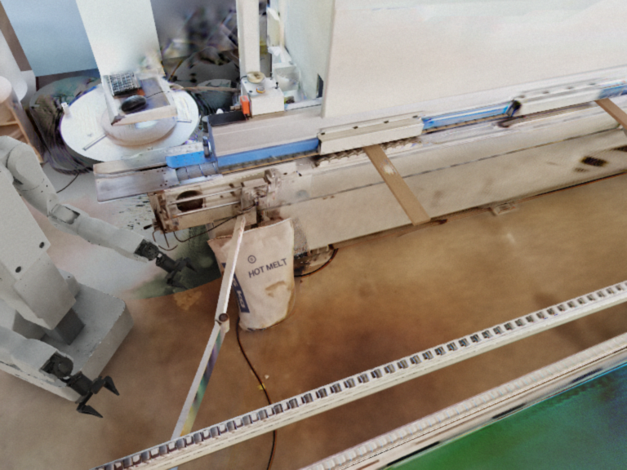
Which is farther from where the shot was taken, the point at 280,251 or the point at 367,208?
the point at 367,208

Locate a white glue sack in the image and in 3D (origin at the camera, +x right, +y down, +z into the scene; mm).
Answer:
(267, 288), at (-246, 285, 2417)

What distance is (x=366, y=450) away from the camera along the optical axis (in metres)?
1.435

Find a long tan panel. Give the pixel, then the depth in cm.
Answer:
(389, 178), 212.6 cm

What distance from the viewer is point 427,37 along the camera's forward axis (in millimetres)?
1880

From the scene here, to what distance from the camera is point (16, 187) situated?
5.548 ft

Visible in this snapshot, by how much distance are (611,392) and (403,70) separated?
150.7cm

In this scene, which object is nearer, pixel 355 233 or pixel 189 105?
pixel 189 105

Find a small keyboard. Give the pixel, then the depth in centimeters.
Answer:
(121, 83), 191.6 centimeters

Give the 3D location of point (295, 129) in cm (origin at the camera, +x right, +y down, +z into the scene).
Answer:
(-8.3, -47.9, 205.5)

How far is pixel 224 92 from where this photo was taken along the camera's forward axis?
10.298ft

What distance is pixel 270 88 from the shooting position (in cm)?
194.5

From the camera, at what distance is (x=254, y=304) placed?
244.9cm

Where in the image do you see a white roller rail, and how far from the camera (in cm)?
(551,372), 165.3 cm

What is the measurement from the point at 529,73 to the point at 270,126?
135.4 centimetres

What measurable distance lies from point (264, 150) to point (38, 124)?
1.848m

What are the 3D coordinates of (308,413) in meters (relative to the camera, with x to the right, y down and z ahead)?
(-0.017, 0.580, 1.473)

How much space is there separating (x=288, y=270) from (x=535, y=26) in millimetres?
1663

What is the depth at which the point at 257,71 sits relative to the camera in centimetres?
195.4

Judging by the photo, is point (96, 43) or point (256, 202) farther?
point (256, 202)

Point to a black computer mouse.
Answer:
[131, 102]

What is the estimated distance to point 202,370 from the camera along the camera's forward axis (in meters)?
1.733
